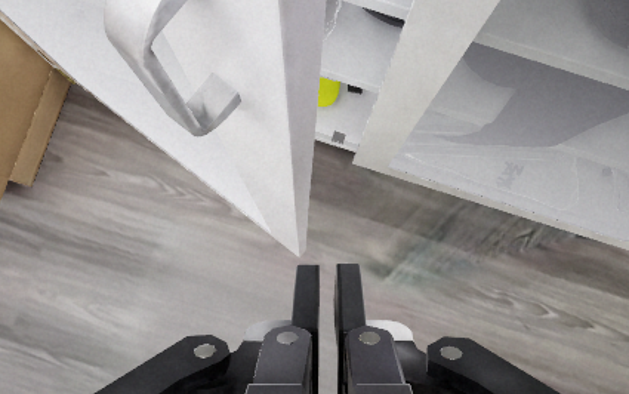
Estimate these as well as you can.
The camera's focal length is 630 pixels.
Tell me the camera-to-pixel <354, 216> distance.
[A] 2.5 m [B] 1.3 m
[B] 1.3 m

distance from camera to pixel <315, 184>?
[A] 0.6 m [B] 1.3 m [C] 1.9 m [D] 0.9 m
[B] 1.3 m

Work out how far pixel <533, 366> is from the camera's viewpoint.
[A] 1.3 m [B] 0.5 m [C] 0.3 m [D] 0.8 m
[A] 1.3 m

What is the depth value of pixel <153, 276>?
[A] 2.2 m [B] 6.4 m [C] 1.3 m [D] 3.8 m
[C] 1.3 m

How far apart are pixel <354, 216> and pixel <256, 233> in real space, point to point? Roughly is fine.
0.2 m

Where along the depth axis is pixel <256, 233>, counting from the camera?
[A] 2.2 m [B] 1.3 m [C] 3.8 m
[B] 1.3 m

